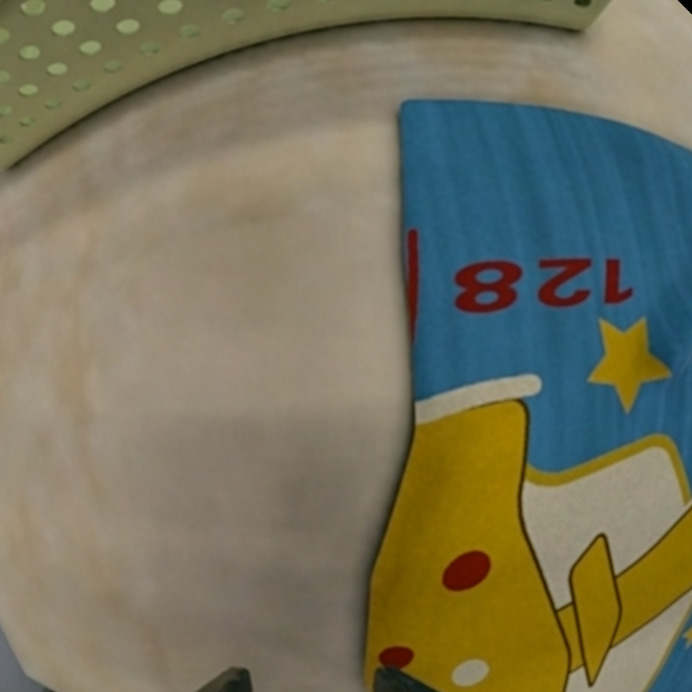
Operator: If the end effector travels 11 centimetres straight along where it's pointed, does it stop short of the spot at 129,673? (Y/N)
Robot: N.
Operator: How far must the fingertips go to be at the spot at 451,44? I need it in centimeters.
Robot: 20.1 centimetres.
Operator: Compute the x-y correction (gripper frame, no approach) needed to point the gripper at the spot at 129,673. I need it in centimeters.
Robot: 9.3 centimetres left; 8.7 centimetres down.
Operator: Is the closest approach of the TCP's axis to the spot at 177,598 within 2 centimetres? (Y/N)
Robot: N.
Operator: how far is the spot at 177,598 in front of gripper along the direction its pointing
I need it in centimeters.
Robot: 4.4 centimetres.
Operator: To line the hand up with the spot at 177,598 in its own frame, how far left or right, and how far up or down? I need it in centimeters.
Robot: 5.2 centimetres left; 2.1 centimetres down.
